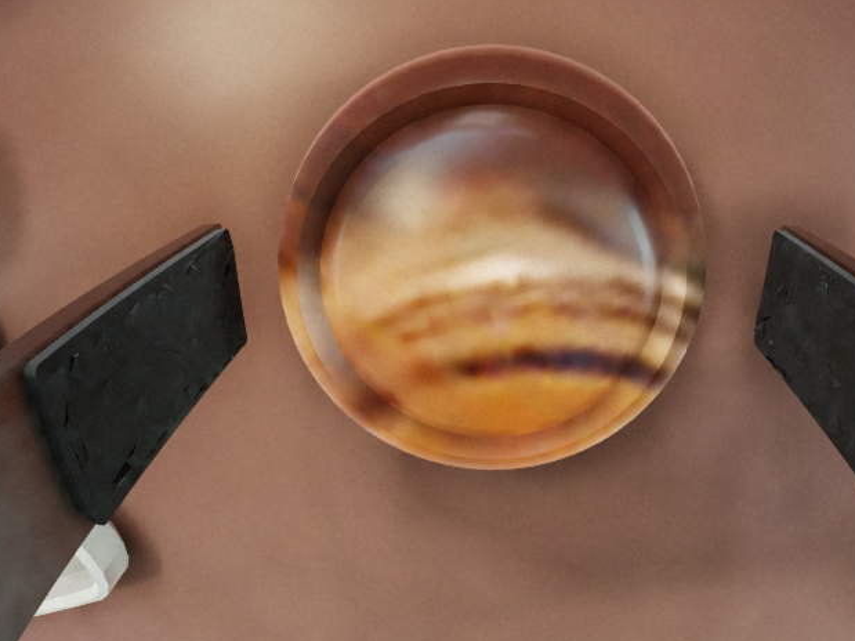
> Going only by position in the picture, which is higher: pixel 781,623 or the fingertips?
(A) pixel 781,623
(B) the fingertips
B
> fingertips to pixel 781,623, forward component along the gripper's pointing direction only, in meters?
0.010 m
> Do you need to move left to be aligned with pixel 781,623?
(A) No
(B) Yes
A
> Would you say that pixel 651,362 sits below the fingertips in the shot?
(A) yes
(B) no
A
